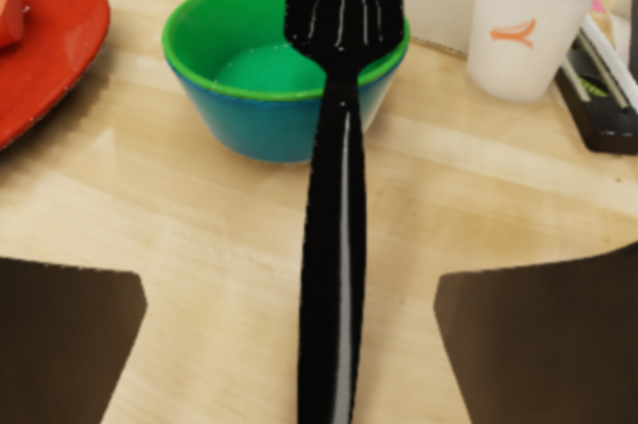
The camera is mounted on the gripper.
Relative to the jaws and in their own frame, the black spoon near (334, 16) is two centimetres right, four centimetres up and thirteen centimetres forward.
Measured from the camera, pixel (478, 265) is eighteen centimetres away.
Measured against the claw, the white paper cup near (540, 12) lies right.
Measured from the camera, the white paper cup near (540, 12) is twenty-one centimetres away.
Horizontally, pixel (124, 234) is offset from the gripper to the left.
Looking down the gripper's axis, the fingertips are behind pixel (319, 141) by six centimetres.
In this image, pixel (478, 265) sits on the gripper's right.
